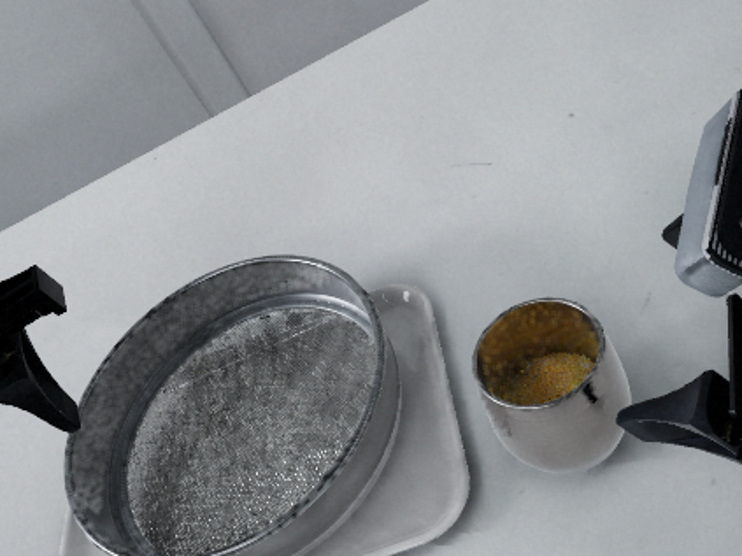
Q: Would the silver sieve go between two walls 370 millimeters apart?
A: yes
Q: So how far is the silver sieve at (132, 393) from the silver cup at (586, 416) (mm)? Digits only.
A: 324
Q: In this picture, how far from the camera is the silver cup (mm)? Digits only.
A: 389
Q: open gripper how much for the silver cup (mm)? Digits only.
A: 70
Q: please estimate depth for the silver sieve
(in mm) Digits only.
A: 549
